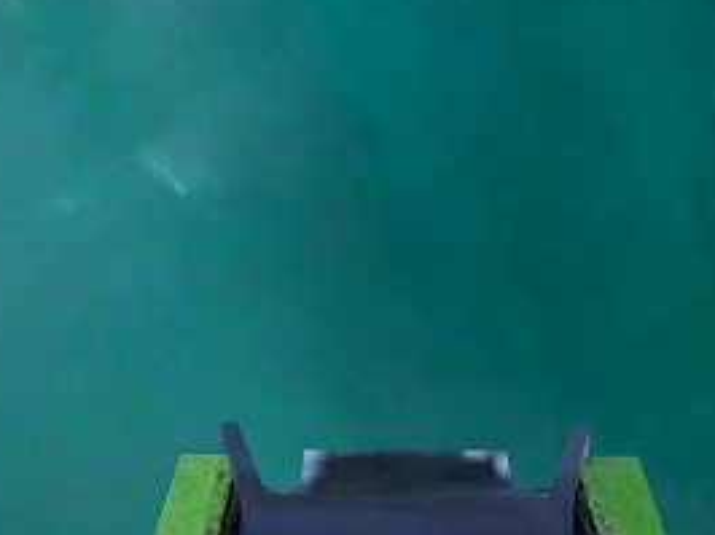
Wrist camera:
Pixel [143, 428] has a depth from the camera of 36.5 centimetres.
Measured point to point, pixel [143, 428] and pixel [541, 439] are 12.9 centimetres apart.
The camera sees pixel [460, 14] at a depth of 31.4 centimetres.
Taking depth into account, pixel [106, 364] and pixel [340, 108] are 11.2 centimetres apart.
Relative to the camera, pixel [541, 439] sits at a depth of 36.4 centimetres.
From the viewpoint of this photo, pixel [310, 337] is 35.2 centimetres away.
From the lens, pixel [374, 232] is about 33.9 centimetres away.
